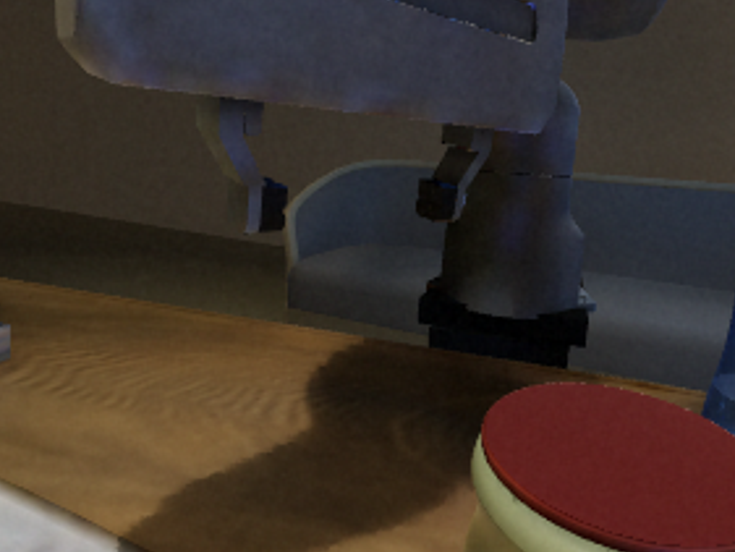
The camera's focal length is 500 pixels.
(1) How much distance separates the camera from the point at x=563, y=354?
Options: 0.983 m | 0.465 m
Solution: 0.465 m
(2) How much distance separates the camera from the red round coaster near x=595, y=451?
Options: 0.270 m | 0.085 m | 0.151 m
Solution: 0.151 m
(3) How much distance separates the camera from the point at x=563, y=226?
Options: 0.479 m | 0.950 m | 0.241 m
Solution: 0.479 m
